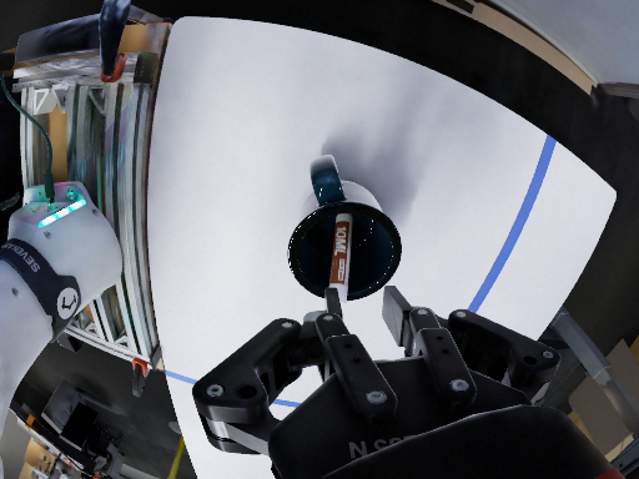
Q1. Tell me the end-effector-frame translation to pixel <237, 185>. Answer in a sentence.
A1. Measured from the fingertips in the gripper frame, pixel <237, 185> lies 11.6 centimetres to the left, 6.9 centimetres up and 16.7 centimetres forward.

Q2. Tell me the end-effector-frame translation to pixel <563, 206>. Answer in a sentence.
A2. Measured from the fingertips in the gripper frame, pixel <563, 206> lies 36.7 centimetres to the right, 5.6 centimetres up and 15.8 centimetres forward.

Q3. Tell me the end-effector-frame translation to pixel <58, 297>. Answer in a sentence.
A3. Measured from the fingertips in the gripper frame, pixel <58, 297> lies 29.4 centimetres to the left, 2.7 centimetres down and 3.0 centimetres forward.

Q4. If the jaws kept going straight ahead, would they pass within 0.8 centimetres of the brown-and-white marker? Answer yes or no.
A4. no

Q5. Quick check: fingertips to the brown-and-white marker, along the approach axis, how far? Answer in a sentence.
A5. The brown-and-white marker lies ahead of the gripper tips, along the gripper axis, by 11.2 centimetres.

